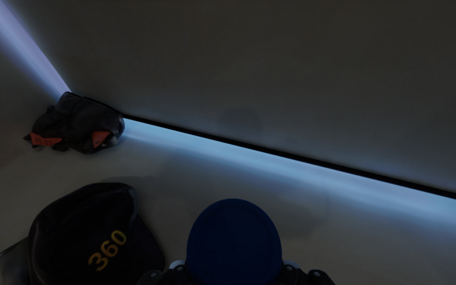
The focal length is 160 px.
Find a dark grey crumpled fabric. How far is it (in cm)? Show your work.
Position in the image: (87, 125)
Endpoints: (72, 149), (77, 94)
Apparent size = √((77 − 72)² + (149 − 94)²) = 55 px
Actual size ≈ 18.0 cm
Depth = focal length × actual size ÷ apparent size = 160 × 18.0 ÷ 55 = 52.4 cm
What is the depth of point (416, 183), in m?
0.373
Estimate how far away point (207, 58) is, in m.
0.317
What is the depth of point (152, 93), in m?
0.435
